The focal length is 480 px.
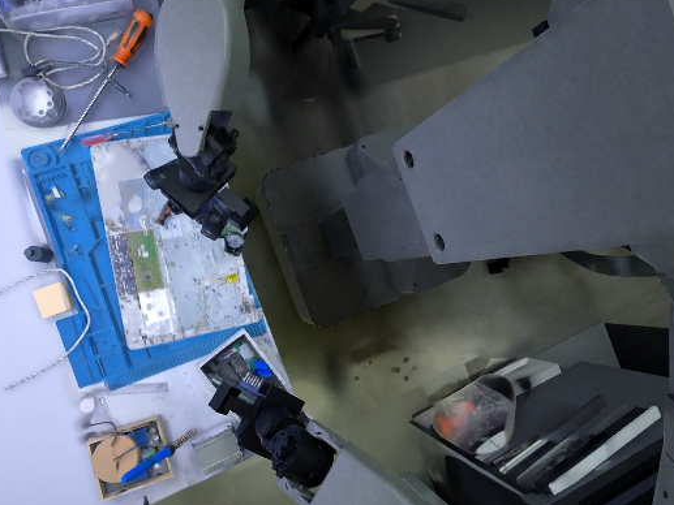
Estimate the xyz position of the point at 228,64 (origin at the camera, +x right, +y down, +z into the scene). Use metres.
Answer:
(-0.123, -0.213, 0.542)

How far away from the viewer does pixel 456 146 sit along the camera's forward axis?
1.793 ft

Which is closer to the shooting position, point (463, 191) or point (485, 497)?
point (463, 191)

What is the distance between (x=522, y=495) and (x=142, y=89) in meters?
1.203

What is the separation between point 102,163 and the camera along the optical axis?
0.847 meters

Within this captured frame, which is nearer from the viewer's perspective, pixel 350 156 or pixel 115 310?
pixel 115 310

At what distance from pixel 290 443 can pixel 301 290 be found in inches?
32.35

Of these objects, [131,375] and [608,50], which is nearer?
[608,50]

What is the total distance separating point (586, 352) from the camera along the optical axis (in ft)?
6.429

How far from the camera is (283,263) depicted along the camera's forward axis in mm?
1535

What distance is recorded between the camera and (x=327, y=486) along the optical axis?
593 millimetres

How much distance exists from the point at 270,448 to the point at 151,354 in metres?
0.333

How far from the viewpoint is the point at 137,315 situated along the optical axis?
0.846 m

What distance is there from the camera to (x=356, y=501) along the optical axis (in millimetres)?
577

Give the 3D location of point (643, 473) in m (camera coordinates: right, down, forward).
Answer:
(0.674, 0.487, 1.095)

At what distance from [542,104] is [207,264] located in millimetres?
646

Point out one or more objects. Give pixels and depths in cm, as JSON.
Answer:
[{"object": "white tool box", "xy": [224, 368], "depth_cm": 86.8}, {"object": "blue silicone mat", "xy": [74, 185], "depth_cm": 83.5}]

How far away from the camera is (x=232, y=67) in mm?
556
